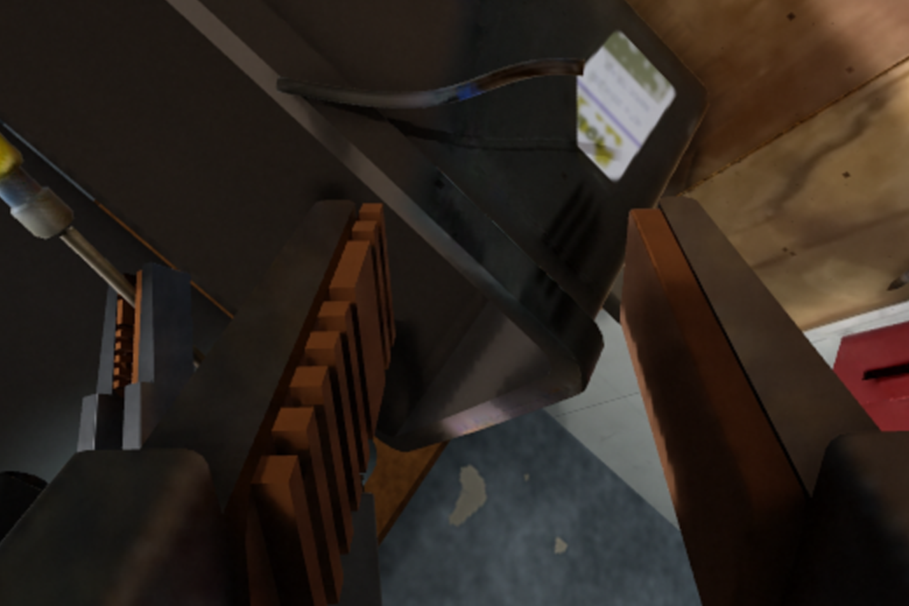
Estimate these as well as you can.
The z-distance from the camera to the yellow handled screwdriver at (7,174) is 19 centimeters.
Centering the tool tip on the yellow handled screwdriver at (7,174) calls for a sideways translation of 13 centimeters left.
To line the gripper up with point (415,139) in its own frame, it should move 3 centimeters left and 5 centimeters down.
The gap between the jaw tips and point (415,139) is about 19 centimeters.
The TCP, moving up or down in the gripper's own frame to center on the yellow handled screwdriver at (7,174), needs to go 3 centimeters down.
